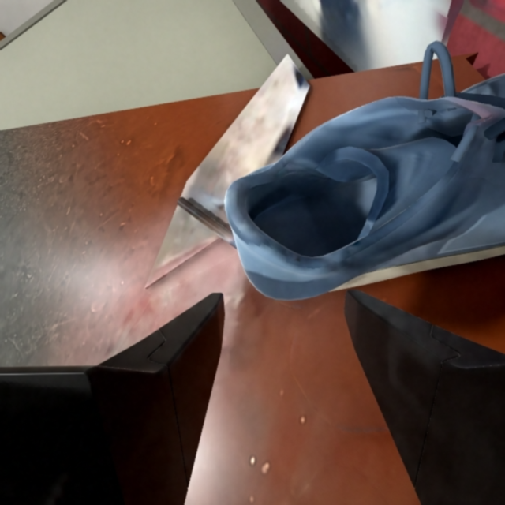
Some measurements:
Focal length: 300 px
Does the direction the gripper faces take it within 2.5 cm of the blue sneaker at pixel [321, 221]? Answer yes or no.
Answer: No
Gripper needs to go left or right to reach the pen?
Answer: Left
What do the fingertips have to move, sideways, up/down and forward/back, to reach the spot at pixel [65, 310]?
Answer: Left by 20.7 cm, then down by 10.3 cm, then forward by 16.2 cm
Going 8.3 cm along the direction the fingers point: short of the blue sneaker still? Answer yes or no.
Answer: Yes
Which is more near to the fingers, the spot at pixel [381, 207] or the spot at pixel [54, 141]?
Answer: The spot at pixel [381, 207]
If the end effector travels 20 cm straight along where it's pointed, does it stop short of the pen? Answer yes or no.
Answer: No
